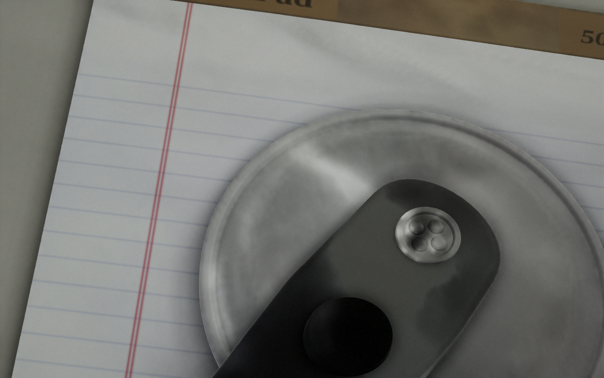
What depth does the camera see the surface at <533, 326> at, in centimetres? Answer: 39.8 centimeters
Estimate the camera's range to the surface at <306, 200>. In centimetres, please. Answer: 41.4 centimeters
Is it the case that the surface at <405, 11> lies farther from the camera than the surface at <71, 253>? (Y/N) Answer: Y
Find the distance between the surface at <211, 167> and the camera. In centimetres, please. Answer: 43.3 centimeters
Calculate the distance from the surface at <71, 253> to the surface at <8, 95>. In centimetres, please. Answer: 6.9 centimeters
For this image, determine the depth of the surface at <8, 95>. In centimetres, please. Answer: 44.8 centimeters
